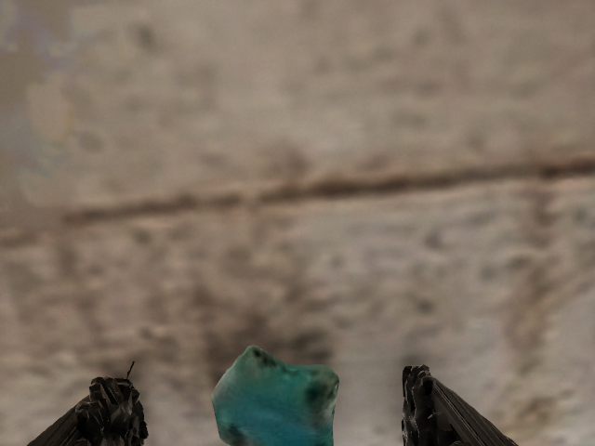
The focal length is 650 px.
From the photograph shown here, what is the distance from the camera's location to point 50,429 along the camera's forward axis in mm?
76

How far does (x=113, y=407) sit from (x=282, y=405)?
0.074 feet

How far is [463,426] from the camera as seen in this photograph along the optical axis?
7.6cm

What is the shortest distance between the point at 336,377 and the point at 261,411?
1.1 cm

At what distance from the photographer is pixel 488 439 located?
7.2 cm

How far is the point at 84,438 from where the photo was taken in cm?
7.5

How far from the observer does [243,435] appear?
9.4 cm

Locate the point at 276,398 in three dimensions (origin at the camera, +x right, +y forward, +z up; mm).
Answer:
(-3, 89, -24)

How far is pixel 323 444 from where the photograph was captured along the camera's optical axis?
96 millimetres

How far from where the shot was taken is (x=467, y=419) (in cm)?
7.8

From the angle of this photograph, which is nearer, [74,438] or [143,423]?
[74,438]

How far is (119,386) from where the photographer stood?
0.293 ft

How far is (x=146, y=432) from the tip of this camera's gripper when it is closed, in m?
0.019

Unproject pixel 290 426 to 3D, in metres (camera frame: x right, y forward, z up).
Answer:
(-0.001, 0.092, -0.029)

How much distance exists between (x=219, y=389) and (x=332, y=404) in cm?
1.6

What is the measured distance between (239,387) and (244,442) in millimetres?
11

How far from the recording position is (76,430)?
7.6 centimetres

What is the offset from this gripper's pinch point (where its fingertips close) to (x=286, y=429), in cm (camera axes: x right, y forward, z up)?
(0.3, -0.5, -0.2)

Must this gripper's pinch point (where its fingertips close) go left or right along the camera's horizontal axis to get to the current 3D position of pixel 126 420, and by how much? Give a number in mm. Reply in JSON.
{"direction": "left", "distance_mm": 19}

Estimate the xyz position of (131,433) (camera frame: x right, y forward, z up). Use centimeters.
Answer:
(-2.4, 9.3, -3.0)

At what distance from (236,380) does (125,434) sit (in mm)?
17
